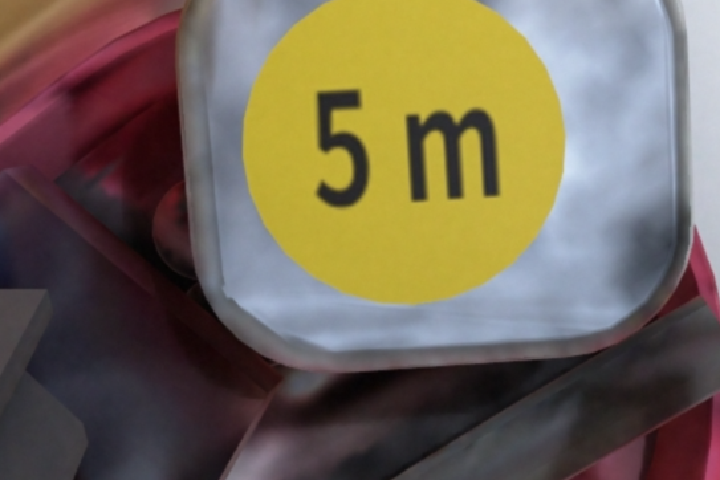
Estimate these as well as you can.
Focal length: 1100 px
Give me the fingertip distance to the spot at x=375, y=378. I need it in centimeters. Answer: Around 5.2 centimetres
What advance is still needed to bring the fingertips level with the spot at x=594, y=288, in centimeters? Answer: Around 0.9 centimetres
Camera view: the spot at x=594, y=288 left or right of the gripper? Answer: Right
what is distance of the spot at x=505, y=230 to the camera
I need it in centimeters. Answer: Around 13.0 centimetres
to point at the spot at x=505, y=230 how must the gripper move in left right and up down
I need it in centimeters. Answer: 0.9 centimetres to the right; 0.2 centimetres up
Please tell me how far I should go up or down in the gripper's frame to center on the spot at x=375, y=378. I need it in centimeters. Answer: 4.0 centimetres down
